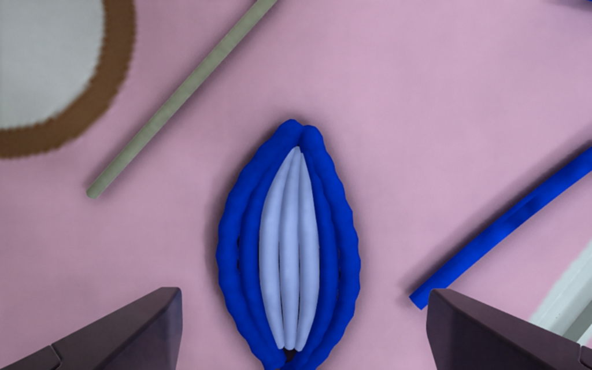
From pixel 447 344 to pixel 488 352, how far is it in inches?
0.60

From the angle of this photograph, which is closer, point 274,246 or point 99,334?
point 99,334

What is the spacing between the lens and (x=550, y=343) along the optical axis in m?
0.08

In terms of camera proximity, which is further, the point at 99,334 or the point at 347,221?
the point at 347,221

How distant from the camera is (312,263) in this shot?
143 millimetres

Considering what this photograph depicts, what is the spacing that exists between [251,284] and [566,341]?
0.08 metres

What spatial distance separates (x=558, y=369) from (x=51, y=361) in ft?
0.22

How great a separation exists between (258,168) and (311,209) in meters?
0.02

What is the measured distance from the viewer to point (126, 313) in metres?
0.09

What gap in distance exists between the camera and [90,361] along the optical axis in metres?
0.07

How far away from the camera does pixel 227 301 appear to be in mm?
145

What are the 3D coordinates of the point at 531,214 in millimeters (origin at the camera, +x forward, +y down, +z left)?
(142, 8, -63)

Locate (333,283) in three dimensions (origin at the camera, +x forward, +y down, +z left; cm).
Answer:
(14.5, 2.7, -1.0)

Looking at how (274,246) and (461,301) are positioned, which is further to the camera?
(274,246)

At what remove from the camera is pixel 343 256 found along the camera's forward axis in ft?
0.47

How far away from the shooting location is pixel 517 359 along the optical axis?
0.08 metres

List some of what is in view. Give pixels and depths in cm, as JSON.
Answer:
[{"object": "blue petal", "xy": [303, 176], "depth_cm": 13.7}, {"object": "thin stick", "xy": [219, 54], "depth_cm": 13.1}]

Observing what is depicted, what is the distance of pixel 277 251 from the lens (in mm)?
143
